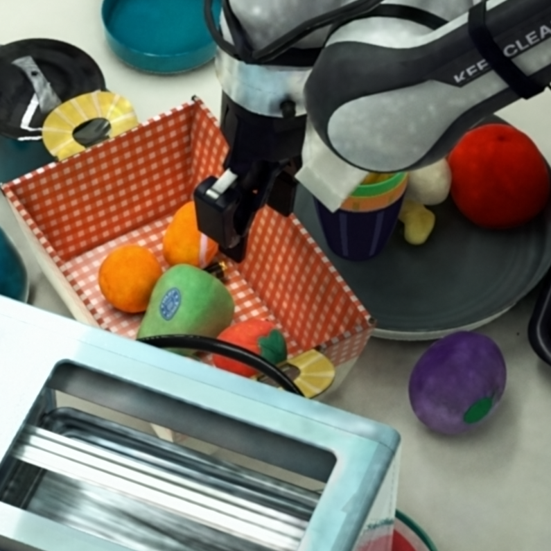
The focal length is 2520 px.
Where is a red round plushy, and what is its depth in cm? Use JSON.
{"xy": [486, 156], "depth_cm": 200.3}
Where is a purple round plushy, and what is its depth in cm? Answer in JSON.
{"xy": [459, 395], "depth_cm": 188.6}
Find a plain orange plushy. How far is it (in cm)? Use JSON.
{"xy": [129, 272], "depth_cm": 197.4}
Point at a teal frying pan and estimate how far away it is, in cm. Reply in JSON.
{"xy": [161, 26], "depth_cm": 220.6}
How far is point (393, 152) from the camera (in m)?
1.572
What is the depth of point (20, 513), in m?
1.656
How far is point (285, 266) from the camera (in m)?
1.961
